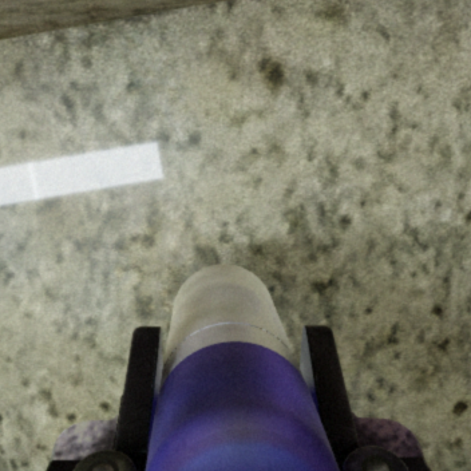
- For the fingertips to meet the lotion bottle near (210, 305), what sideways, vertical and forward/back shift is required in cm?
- The gripper-frame move from the fingertips to the lotion bottle near (210, 305) is 0.5 cm left, 0.4 cm up and 1.5 cm forward.
